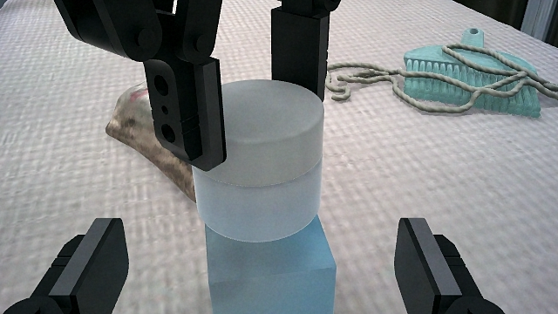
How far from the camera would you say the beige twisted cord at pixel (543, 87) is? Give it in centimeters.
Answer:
41.7
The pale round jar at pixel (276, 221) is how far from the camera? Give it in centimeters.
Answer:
17.8
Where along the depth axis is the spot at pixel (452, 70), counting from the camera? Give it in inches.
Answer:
18.5
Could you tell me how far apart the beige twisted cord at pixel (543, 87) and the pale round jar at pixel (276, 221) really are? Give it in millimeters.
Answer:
337
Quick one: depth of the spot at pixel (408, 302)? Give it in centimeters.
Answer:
14.2
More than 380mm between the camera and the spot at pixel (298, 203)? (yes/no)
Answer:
no
